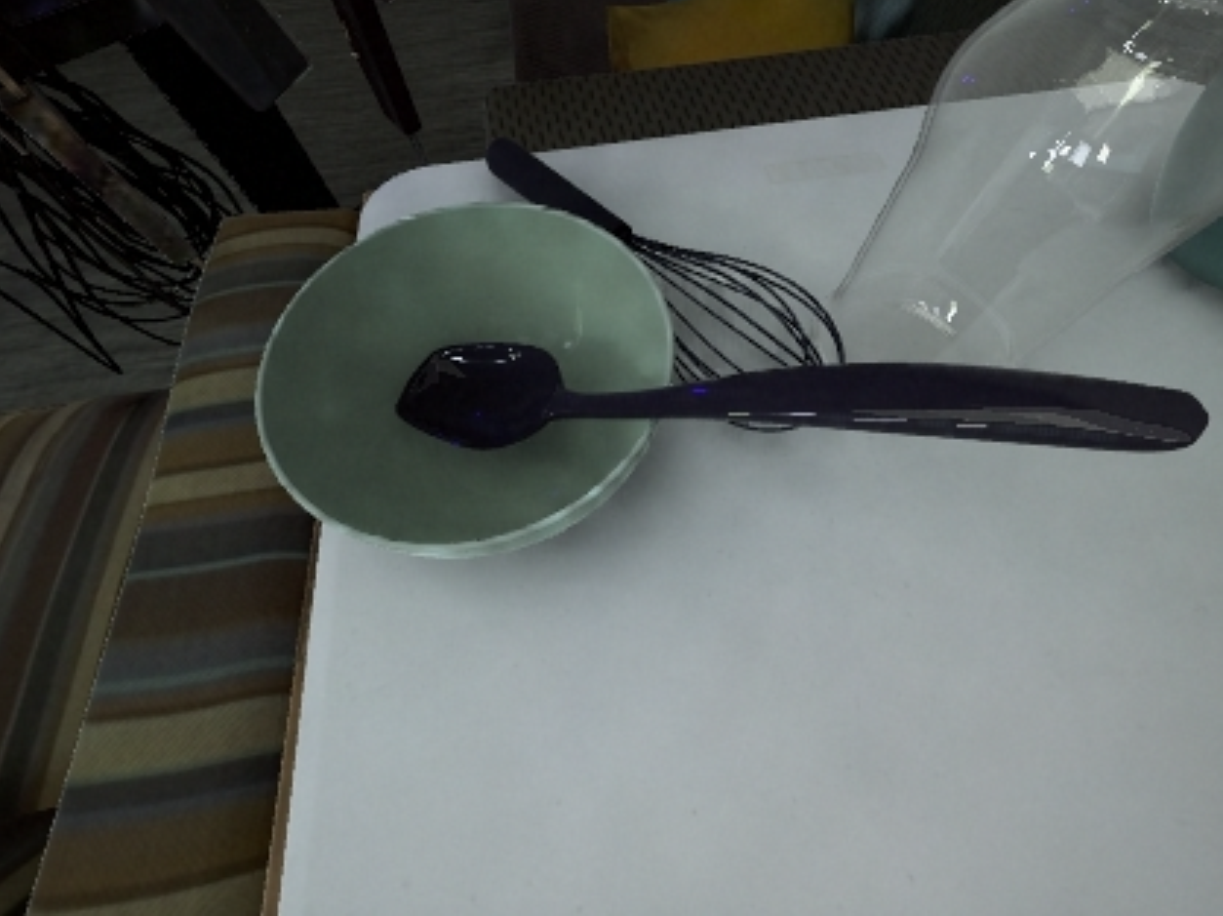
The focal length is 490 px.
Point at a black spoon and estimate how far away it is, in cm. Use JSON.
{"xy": [484, 378], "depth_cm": 23.1}
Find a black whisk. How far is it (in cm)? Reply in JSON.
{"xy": [513, 171], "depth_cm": 29.3}
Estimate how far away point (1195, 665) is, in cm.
19.2
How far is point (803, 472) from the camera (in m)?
0.230
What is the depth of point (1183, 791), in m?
0.175
